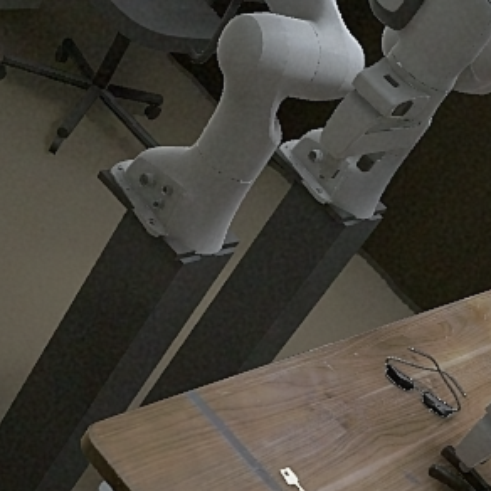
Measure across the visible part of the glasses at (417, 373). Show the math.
Real size ~ 13.5 cm
Edges: (393, 356), (460, 405)
Apparent size = sqrt((460 - 393)**2 + (405 - 356)**2) = 83 px
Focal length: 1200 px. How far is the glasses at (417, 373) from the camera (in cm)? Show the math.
Distance from the camera = focal length * real size / apparent size = 1200 * 13.5 / 83 = 195.2 cm
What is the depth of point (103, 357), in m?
2.083
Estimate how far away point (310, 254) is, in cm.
235.0
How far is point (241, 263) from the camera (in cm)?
246.2
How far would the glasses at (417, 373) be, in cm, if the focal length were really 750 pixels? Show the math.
Distance from the camera = focal length * real size / apparent size = 750 * 13.5 / 83 = 122.0 cm
